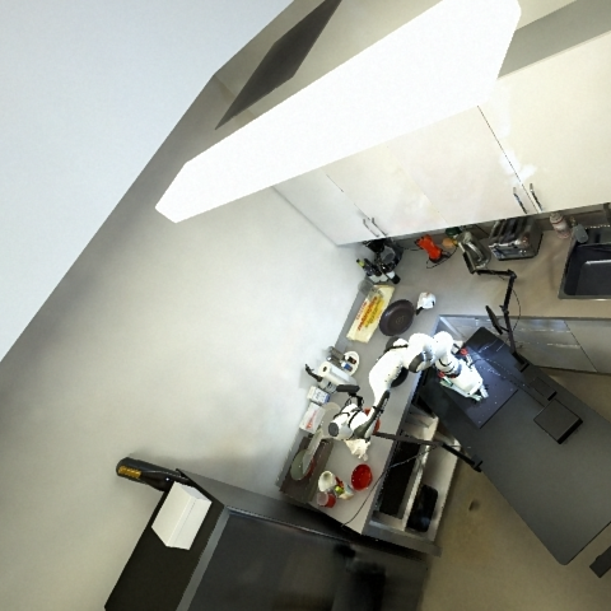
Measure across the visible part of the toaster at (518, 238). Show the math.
Real span ≈ 35.1 cm
Edge pixels: (487, 243), (543, 235)
Span in the image = √((543 - 487)² + (243 - 235)²) = 57 px
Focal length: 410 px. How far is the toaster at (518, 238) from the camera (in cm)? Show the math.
Distance from the camera = focal length · real span / span in the image = 410 · 35.1 / 57 = 252.5 cm
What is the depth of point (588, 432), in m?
1.953
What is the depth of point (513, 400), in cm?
226.7
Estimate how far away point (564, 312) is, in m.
2.321
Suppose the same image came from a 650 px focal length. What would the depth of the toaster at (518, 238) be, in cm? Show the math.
Distance from the camera = focal length · real span / span in the image = 650 · 35.1 / 57 = 400.3 cm
